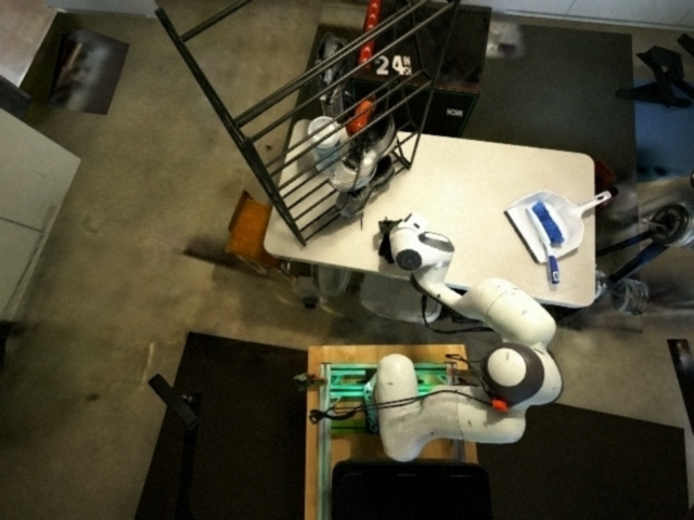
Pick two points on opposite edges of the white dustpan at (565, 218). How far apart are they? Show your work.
Actual size ≈ 21.9 cm
Edges: (550, 191), (580, 245)
Apparent size = √((580 - 550)² + (245 - 191)²) = 62 px
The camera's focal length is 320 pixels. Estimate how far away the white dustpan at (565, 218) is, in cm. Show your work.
Distance = focal length × actual size / apparent size = 320 × 21.9 / 62 = 113.0 cm
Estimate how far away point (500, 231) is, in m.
1.19
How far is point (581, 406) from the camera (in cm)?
180.1
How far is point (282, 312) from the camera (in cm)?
201.4
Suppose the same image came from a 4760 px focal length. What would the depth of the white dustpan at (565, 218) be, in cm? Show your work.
Distance = focal length × actual size / apparent size = 4760 × 21.9 / 62 = 1681.4 cm
